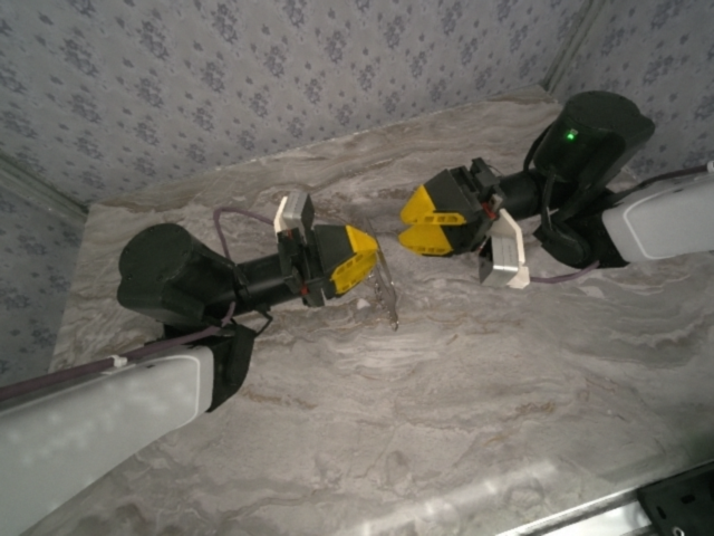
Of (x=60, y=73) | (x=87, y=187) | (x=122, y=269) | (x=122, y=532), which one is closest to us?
(x=122, y=269)

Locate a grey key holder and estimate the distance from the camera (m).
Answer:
[382, 259], 0.287 m

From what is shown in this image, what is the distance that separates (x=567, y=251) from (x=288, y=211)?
30.3cm

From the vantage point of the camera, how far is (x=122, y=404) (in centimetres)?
14.8

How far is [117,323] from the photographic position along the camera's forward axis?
43.9 cm

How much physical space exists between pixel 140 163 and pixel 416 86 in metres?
0.64

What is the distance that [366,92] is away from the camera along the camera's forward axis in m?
0.56

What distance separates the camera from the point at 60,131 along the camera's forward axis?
18.41 inches

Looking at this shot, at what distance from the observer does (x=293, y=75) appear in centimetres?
49.4

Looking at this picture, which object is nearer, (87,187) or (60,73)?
(60,73)

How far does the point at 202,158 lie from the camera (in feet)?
1.91

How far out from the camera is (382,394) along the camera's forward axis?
0.36m

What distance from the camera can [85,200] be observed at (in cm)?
59.4

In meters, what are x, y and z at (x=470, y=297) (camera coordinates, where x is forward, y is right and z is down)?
(0.410, 0.182, 0.048)

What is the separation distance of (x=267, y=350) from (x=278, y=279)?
0.19m

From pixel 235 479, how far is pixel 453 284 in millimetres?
412

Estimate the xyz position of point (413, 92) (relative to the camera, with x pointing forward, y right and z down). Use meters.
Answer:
(0.587, 0.130, -0.406)

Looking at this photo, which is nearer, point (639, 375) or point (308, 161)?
point (639, 375)
